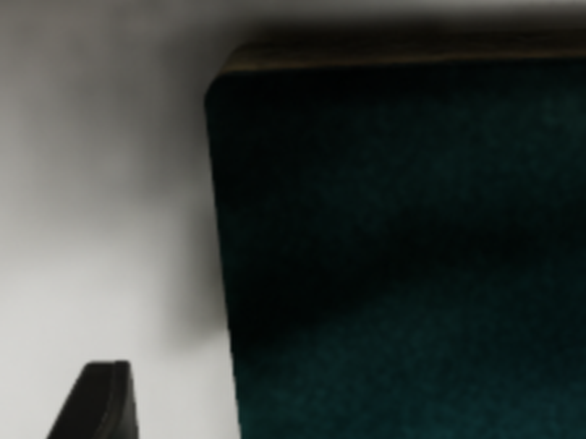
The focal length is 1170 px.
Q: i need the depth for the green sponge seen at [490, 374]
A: The depth is 15.7 centimeters.
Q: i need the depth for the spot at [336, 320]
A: The depth is 15.6 centimeters.
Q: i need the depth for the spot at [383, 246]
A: The depth is 15.2 centimeters.
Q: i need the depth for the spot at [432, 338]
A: The depth is 15.6 centimeters.
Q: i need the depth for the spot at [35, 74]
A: The depth is 16.7 centimeters.
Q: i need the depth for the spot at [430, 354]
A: The depth is 15.6 centimeters.
